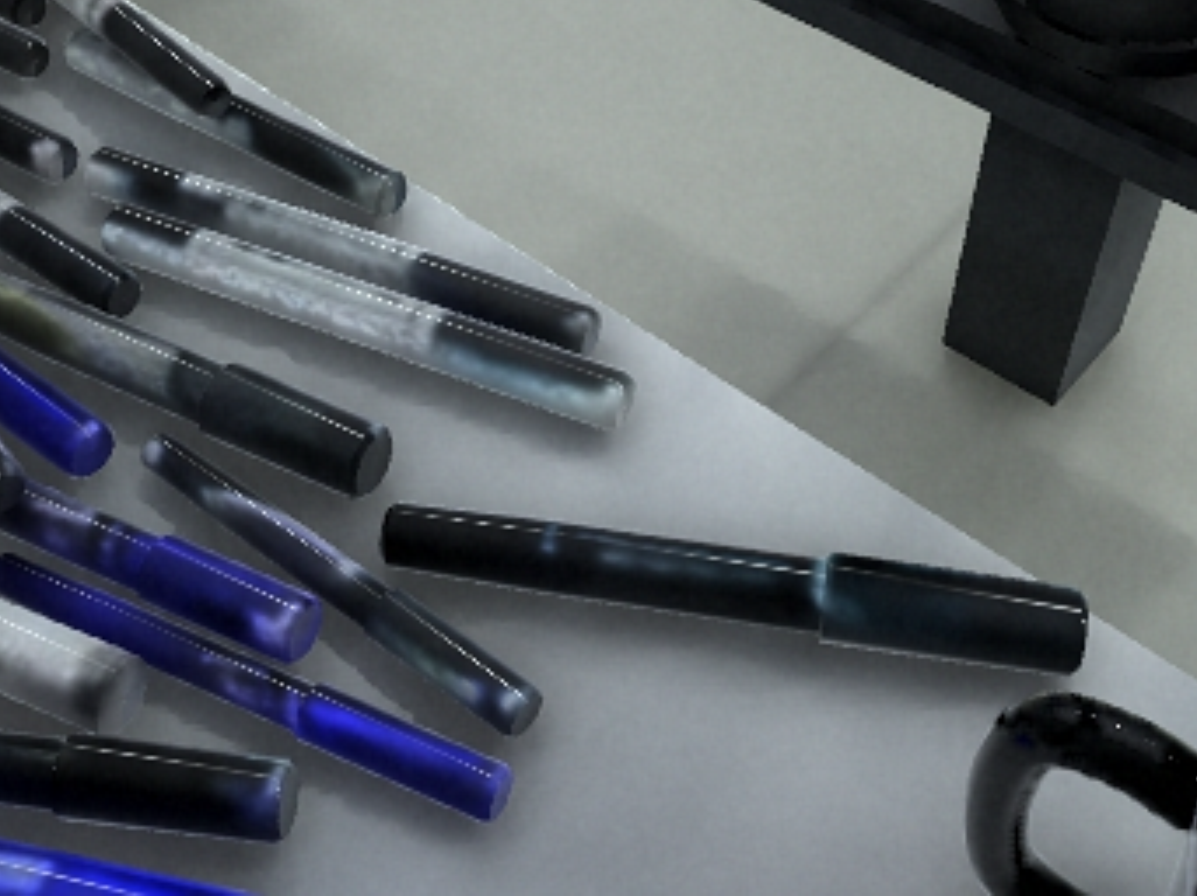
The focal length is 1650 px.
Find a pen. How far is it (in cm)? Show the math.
Location: (894, 600)
Opposite edges: (381, 533), (1087, 634)
Size in pixels = sqrt((1087 - 381)**2 + (634 - 533)**2) = 713 px
Physical size ~ 13.8 cm
Depth = focal length * physical size / size in pixels = 1650 * 13.8 / 713 = 31.9 cm
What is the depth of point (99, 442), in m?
0.360
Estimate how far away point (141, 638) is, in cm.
32.6
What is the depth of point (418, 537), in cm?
33.4
